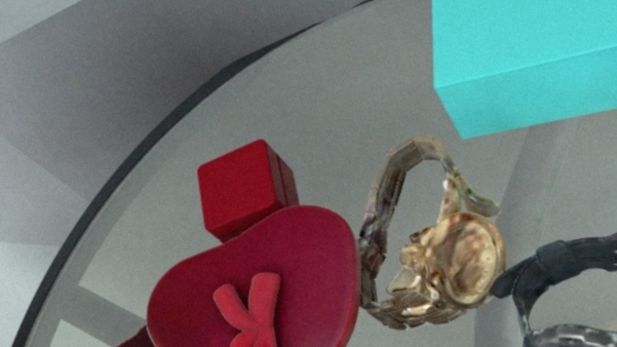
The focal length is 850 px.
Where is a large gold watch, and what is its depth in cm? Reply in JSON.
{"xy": [435, 267], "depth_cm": 44.6}
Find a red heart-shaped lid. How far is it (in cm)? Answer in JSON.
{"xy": [235, 340], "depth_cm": 47.0}
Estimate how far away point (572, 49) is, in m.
0.442
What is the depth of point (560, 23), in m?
0.452
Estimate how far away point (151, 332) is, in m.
0.506
